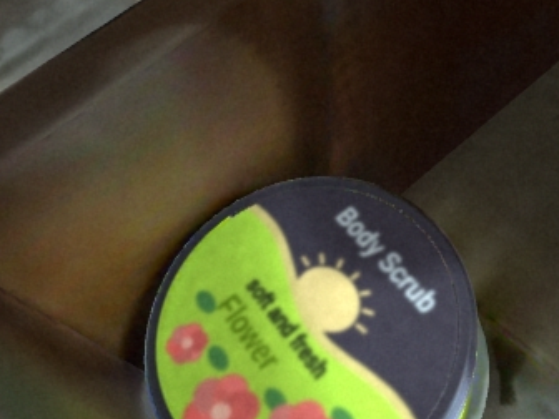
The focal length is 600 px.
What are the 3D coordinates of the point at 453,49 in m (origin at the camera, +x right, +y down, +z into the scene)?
(0.062, -0.057, 0.208)

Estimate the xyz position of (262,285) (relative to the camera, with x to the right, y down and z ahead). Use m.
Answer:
(-0.004, 0.020, 0.162)

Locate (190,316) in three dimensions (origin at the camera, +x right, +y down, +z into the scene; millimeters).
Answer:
(-23, 28, 163)

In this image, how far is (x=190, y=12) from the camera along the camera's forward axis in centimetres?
14.5

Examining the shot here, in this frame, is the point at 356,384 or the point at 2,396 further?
the point at 356,384

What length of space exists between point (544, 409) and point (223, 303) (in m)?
0.12

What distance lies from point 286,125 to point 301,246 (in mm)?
39

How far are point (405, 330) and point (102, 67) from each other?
93 mm

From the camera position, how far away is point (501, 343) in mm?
206

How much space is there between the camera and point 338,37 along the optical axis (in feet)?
0.56

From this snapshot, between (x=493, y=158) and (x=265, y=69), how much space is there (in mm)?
127

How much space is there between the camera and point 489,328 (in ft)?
0.69

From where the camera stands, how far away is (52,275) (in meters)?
0.16

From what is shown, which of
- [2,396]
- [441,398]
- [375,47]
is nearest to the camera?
[2,396]

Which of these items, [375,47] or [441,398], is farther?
[375,47]

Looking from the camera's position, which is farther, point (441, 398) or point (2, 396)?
point (441, 398)

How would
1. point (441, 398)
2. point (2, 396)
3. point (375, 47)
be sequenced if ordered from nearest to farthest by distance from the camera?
point (2, 396), point (441, 398), point (375, 47)

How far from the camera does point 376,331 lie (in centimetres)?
14.7

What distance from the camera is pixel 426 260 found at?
15.3 centimetres

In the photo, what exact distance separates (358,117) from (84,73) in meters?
0.09

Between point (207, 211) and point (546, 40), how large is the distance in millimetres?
166

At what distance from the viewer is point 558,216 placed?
22.5 centimetres

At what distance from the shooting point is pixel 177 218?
0.18 m
